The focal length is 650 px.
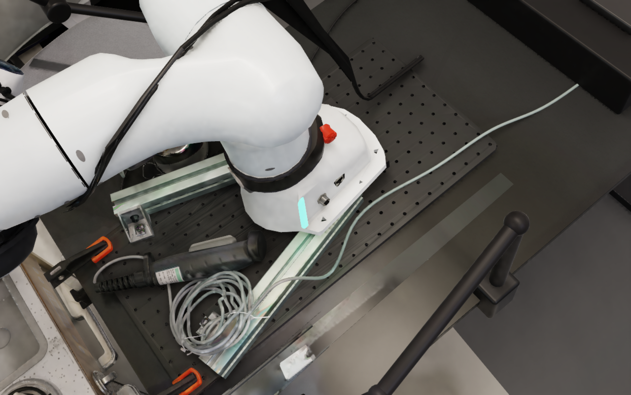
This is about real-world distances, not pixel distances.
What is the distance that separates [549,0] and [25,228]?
824mm

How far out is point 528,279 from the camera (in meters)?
1.628

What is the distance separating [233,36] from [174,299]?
48.5 cm

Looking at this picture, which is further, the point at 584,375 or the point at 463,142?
the point at 584,375

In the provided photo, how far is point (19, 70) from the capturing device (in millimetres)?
1074

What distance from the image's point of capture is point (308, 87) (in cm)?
60.7

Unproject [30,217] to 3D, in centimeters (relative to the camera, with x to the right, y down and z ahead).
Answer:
(-26.9, 1.9, 61.3)

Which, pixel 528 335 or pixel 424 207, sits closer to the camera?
pixel 424 207

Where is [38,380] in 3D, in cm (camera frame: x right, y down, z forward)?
(-47.1, 31.1, 110.5)

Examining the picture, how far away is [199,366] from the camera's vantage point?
36.45 inches

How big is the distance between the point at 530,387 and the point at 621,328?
0.262 m

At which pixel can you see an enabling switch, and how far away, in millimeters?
[195, 267], 954 millimeters

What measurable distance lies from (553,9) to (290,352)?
658 millimetres

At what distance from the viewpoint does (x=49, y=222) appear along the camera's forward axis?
1.078 meters

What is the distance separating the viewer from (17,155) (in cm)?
57.1

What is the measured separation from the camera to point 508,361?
1.553 metres

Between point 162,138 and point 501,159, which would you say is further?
point 501,159

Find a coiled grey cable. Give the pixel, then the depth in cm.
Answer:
[197, 350], 86.0 cm

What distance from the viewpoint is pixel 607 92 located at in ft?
3.268
